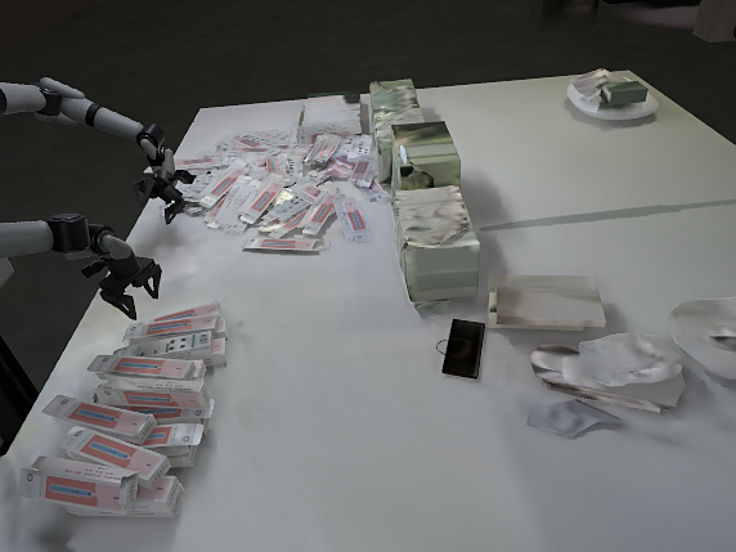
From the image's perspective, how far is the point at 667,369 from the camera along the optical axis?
99.2 centimetres

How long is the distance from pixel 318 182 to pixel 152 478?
43.92 inches

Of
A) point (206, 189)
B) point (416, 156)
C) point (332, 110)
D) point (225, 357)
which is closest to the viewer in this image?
point (225, 357)

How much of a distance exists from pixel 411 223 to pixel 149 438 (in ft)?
2.374

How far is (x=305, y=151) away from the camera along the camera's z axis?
198.4 cm

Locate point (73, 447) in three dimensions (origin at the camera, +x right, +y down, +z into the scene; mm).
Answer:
(-506, 294, 933)

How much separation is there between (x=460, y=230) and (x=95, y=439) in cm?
84.0

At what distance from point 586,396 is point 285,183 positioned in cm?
113.6

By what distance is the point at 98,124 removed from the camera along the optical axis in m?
1.519

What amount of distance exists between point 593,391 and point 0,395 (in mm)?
1544

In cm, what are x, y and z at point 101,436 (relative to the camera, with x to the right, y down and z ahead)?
(-46.6, 28.0, 94.6)

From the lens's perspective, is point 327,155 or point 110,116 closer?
point 110,116

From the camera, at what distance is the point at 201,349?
45.46 inches

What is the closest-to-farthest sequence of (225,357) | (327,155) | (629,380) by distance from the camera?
(629,380) < (225,357) < (327,155)

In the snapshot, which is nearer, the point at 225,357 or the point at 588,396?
the point at 588,396

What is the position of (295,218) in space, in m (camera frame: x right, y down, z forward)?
(-0.219, -0.175, 1.629)

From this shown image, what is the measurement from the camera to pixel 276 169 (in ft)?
6.030

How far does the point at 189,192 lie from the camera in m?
1.765

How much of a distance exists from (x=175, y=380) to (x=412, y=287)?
1.817 feet

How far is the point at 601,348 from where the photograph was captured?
3.444 ft

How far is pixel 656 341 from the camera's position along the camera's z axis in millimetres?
1050

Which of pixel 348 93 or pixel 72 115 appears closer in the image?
pixel 72 115

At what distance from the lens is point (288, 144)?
209.4 centimetres
